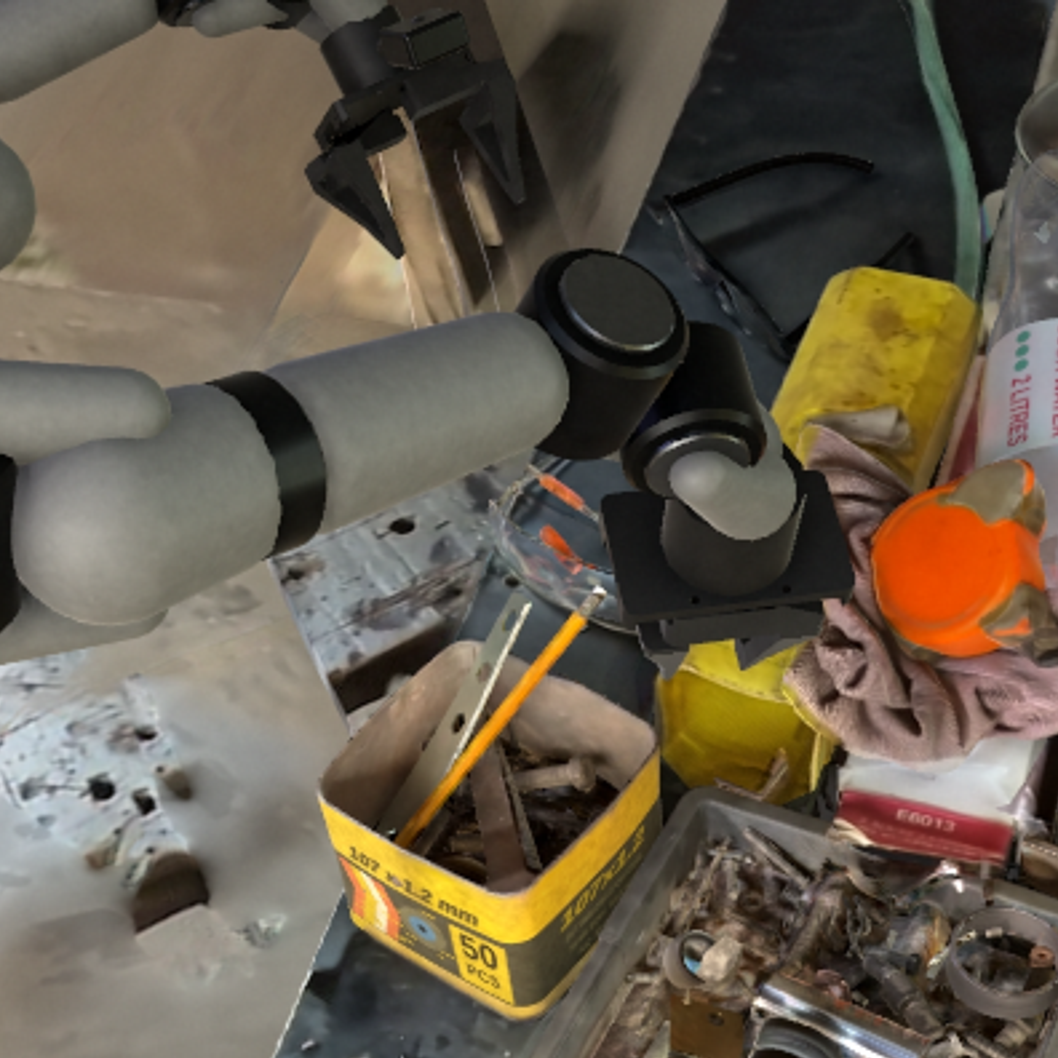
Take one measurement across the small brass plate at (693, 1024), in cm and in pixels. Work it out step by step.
Real span ≈ 3.8 cm
Edges: (670, 1027), (742, 1045)
Span in pixels = √((742 − 670)² + (1045 − 1027)²) = 74 px
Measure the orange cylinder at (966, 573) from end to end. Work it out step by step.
Real span ≈ 8.8 cm
Edges: (948, 483), (983, 651)
Span in pixels = √((983 − 948)² + (651 − 483)²) = 172 px
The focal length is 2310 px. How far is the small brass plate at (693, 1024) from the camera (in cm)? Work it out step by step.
Depth = focal length × real span / span in pixels = 2310 × 3.8 / 74 = 118.6 cm
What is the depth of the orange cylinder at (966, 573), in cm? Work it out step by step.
Depth = focal length × real span / span in pixels = 2310 × 8.8 / 172 = 118.2 cm
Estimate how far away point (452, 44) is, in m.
1.403
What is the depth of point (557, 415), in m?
0.853
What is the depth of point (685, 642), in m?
1.012
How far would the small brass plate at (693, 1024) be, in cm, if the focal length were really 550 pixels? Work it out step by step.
Depth = focal length × real span / span in pixels = 550 × 3.8 / 74 = 28.2 cm
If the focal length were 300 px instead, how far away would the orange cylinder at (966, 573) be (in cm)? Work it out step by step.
Depth = focal length × real span / span in pixels = 300 × 8.8 / 172 = 15.3 cm
